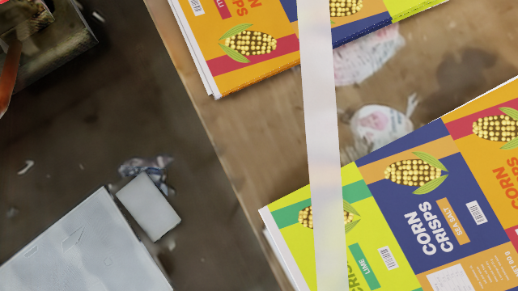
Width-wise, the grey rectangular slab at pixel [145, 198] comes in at 0.3 feet.
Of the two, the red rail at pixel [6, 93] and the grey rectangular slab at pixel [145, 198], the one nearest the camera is the red rail.
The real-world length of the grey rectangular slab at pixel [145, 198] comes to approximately 0.5 feet.
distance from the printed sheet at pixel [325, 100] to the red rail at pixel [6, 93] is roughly 2.2 feet
